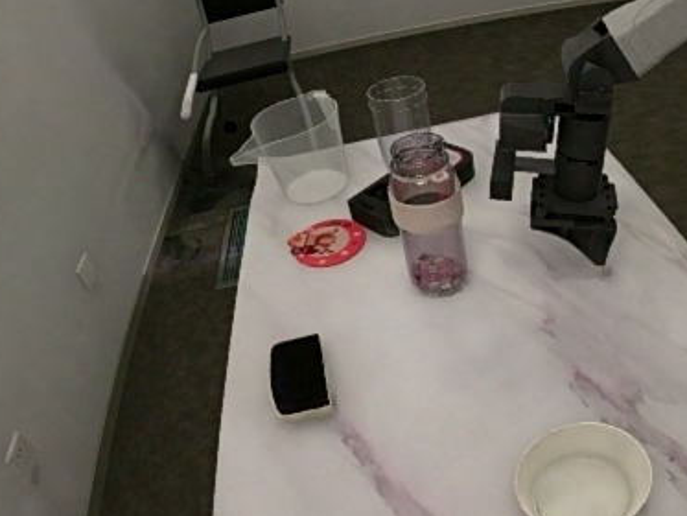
The clear bottle at x=419, y=161 lies at roughly 605 mm from the camera.
Looking through the camera, the translucent plastic measuring jug at x=310, y=133 is about 862 mm away.
The white bowl at x=588, y=498 sits 463 mm from the camera.
Of pixel x=218, y=325 and pixel x=279, y=258, the one farther from the camera is pixel x=218, y=325.
